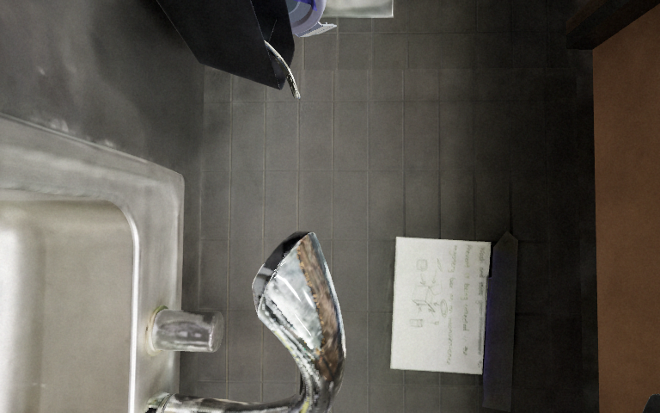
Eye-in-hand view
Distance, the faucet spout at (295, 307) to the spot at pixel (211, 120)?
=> 0.394 m
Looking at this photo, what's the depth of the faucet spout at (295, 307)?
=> 0.205 m
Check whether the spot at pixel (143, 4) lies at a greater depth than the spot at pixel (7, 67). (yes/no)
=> yes
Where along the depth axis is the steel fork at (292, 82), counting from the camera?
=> 0.348 m
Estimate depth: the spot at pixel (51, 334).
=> 0.354 m
